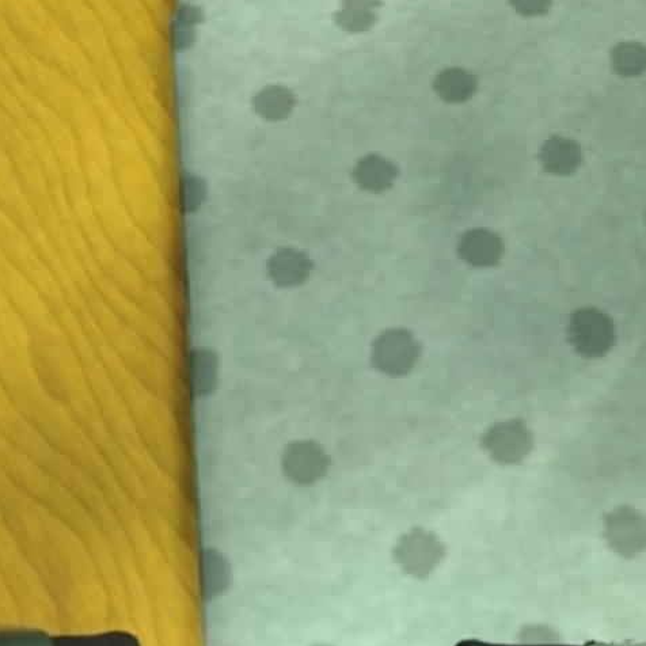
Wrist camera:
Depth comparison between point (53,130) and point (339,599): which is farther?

My answer is point (53,130).

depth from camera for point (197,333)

That's 186mm.

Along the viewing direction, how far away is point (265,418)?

180mm.

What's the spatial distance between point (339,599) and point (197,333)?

approx 55mm

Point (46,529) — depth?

Point (46,529) sits about 179mm away.

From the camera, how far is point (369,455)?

176mm.

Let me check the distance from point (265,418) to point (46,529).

Roughly 43mm.

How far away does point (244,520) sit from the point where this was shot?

Maybe 173mm.

